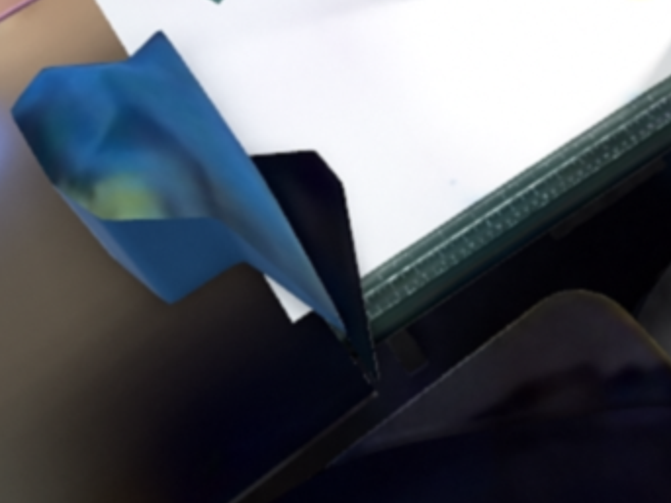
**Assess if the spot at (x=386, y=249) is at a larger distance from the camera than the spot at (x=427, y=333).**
No.

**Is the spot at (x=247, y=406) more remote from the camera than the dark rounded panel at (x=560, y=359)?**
No.

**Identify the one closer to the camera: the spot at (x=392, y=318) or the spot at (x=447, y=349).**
The spot at (x=392, y=318).

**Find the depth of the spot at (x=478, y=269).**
59.6 centimetres.

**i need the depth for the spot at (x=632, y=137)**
59.1 centimetres.

